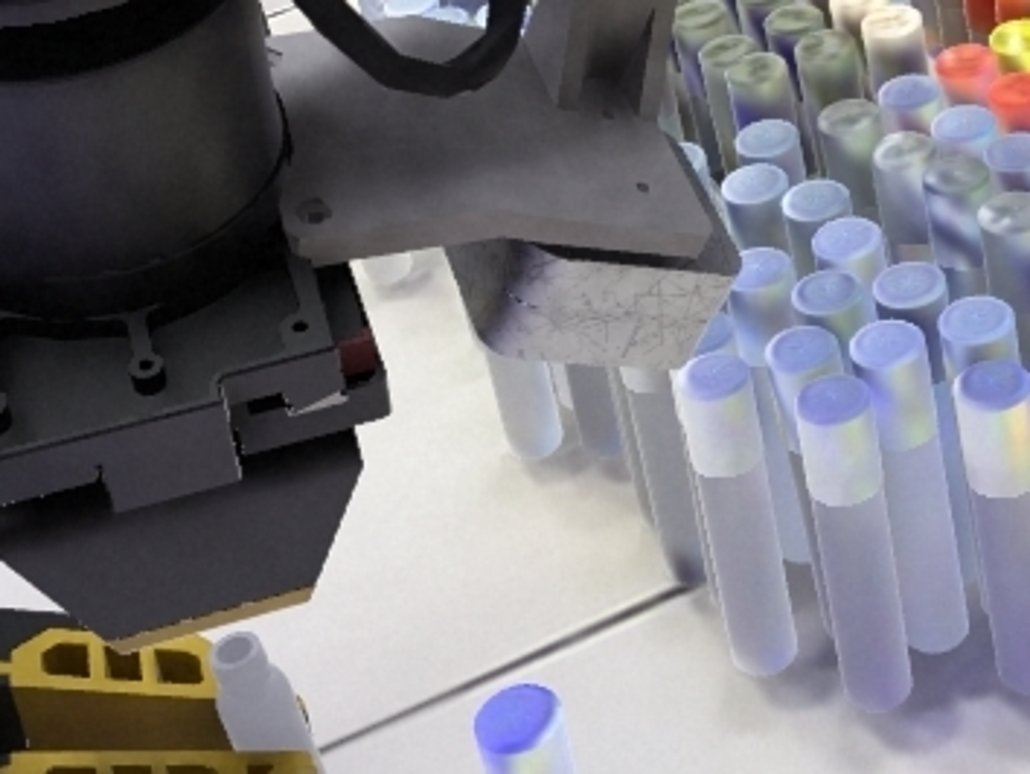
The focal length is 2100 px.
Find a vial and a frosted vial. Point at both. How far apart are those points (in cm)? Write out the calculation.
Vial: pixel (705, 385), depth ~ 44.9 cm
Frosted vial: pixel (260, 696), depth ~ 43.1 cm
Gap in the image plane ~ 11.0 cm
Depth gap = 44.9 - 43.1 = 1.8 cm
Straight-line distance = sqrt(gap in the image plane**2 + depth gap**2) = sqrt(11.0**2 + 1.8**2) = 11.1 cm
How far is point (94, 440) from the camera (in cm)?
29.6
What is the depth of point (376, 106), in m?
0.342
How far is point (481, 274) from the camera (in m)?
0.348
